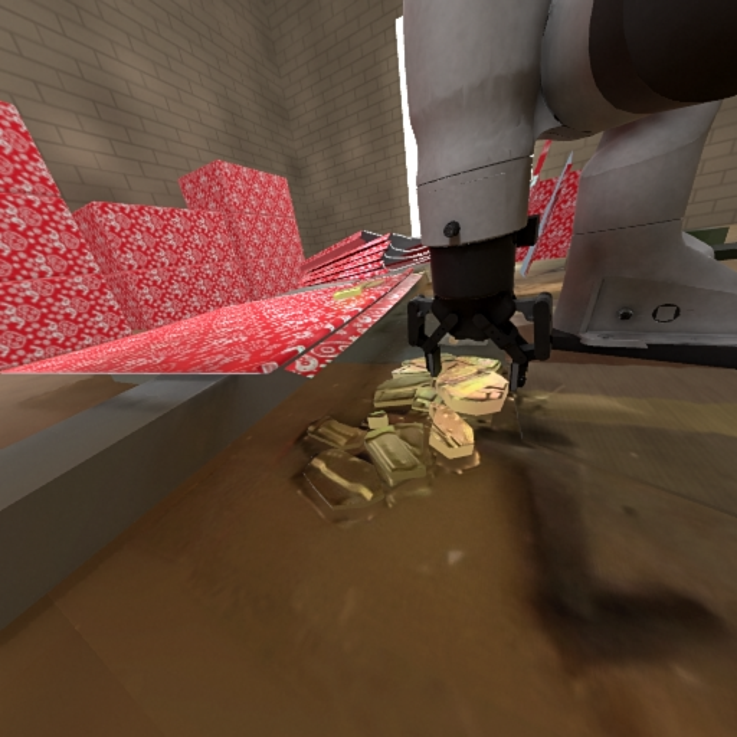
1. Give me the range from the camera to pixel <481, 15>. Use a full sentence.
Seen from the camera, pixel <481, 15> lies at a depth of 14.3 cm.
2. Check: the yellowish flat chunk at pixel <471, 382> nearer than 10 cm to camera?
no
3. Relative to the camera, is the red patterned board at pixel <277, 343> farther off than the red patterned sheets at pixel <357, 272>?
no
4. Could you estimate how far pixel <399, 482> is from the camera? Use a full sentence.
Seen from the camera, pixel <399, 482> lies at a depth of 21.2 cm.
